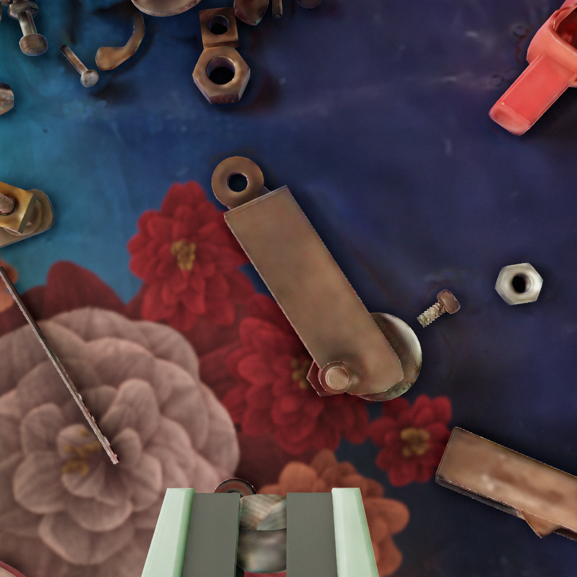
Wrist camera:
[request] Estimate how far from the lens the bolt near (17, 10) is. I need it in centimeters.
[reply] Estimated at 21 cm.
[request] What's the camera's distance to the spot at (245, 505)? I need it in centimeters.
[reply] 11 cm or so.
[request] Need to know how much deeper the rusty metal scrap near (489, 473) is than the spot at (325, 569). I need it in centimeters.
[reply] 11 cm, approximately.
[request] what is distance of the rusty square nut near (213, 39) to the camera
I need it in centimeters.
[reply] Depth: 22 cm.
